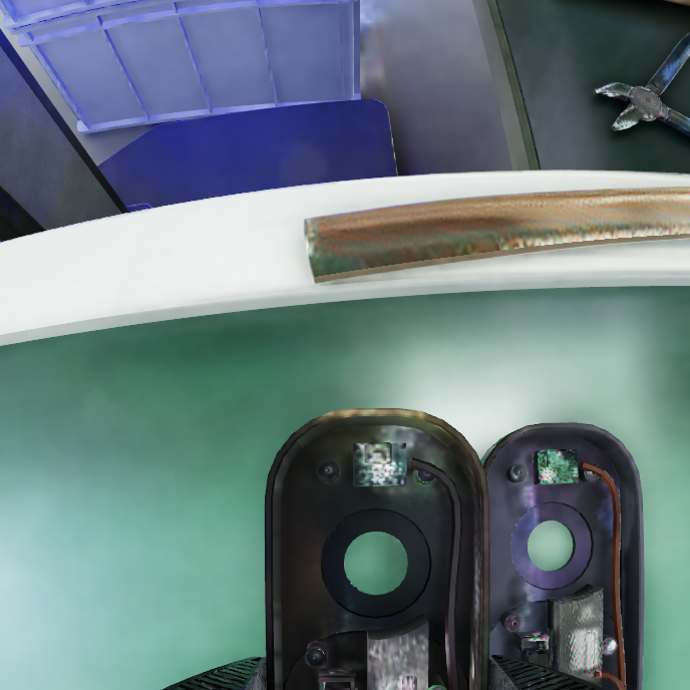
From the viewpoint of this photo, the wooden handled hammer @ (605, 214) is 0.255 m away.
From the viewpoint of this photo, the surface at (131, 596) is 0.246 m away.
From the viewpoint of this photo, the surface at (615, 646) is 0.211 m away.
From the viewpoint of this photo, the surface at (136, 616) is 0.243 m away.
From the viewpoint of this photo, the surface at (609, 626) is 0.230 m away.
